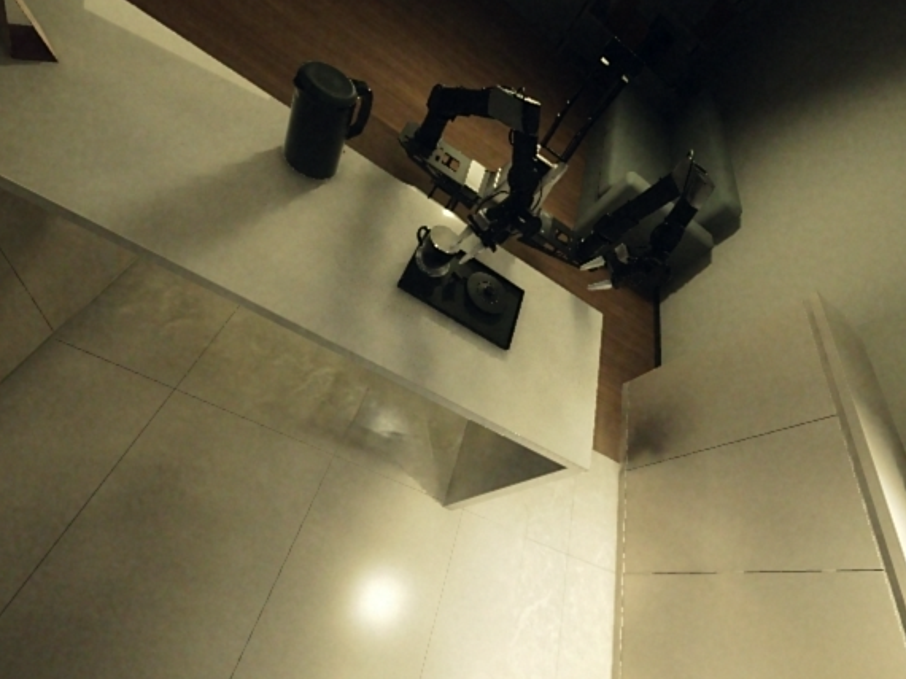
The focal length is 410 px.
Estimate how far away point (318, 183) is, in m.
1.090
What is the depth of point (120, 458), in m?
1.326
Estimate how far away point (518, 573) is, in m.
1.846
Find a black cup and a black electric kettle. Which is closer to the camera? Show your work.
Black cup: pixel (441, 237), depth ≈ 114.4 cm
Black electric kettle: pixel (312, 151), depth ≈ 101.6 cm
Compare the depths: 101.6 < 114.4
Closer: black electric kettle
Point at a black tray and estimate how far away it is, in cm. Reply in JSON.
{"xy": [501, 336], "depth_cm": 118.7}
